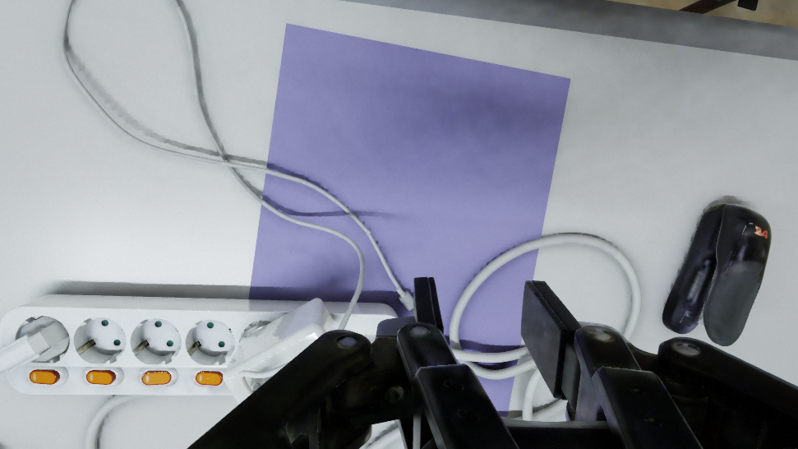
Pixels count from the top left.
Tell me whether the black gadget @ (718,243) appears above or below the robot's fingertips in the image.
above
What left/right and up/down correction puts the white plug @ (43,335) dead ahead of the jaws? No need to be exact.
left: 12 inches / down: 4 inches
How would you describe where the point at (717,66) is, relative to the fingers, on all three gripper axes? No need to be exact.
right: 11 inches / up: 4 inches / forward: 13 inches
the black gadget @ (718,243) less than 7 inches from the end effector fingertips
no
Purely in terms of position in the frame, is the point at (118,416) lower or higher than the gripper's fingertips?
lower
